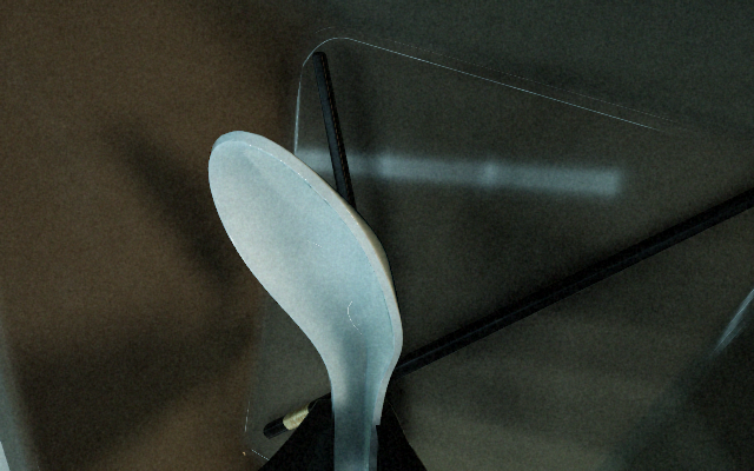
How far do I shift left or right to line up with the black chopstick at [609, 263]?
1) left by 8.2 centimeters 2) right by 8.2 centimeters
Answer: 2
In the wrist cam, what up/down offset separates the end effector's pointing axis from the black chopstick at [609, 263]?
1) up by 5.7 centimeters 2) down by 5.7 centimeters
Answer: 1
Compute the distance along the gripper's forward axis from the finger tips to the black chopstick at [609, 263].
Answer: 0.6 centimeters
